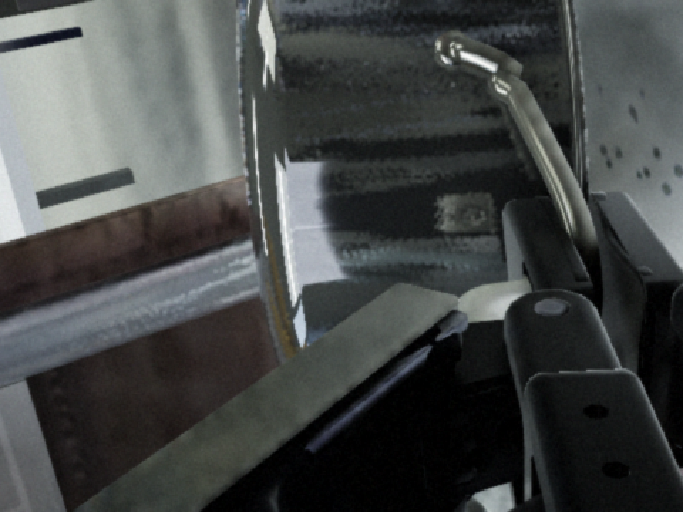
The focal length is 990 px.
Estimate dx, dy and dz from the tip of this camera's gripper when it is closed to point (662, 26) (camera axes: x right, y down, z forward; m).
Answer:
(0.038, -0.053, 0.066)

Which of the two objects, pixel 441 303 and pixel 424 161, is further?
pixel 424 161

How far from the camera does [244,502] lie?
0.307 ft

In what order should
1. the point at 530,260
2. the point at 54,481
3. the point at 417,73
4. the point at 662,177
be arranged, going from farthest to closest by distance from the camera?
the point at 54,481, the point at 662,177, the point at 417,73, the point at 530,260

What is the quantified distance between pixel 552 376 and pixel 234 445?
0.033 meters

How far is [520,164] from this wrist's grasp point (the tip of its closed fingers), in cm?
1.6

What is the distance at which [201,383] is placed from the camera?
1.470 ft

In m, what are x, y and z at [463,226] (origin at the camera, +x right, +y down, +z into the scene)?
(0.022, -0.005, 0.176)

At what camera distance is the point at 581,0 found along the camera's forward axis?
25.9cm

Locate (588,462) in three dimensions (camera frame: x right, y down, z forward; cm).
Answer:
(2.2, 1.9, 8.9)

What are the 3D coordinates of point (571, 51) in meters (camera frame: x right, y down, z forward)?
(0.039, -0.035, 0.168)

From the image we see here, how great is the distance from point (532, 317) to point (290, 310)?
72 mm

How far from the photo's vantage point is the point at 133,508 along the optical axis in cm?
9.0

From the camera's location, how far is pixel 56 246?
1.299 ft

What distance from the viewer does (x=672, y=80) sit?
23.8 centimetres

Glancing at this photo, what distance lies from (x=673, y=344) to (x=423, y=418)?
3.5 centimetres

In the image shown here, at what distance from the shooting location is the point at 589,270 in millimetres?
148

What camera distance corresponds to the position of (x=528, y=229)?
0.499 ft

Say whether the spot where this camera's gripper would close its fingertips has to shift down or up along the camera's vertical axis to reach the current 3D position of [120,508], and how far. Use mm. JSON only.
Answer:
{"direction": "down", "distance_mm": 25}

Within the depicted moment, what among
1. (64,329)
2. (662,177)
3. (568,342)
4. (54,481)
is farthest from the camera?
(54,481)

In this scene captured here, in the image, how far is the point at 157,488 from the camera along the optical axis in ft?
0.302

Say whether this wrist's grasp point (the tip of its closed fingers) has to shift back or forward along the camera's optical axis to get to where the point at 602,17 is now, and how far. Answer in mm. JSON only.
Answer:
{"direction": "forward", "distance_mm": 84}

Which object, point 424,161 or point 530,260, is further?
point 424,161

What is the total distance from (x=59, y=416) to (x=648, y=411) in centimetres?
36.1

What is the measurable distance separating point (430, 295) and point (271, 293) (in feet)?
0.233

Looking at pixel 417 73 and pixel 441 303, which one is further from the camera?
pixel 417 73

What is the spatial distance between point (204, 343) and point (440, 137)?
0.286 metres
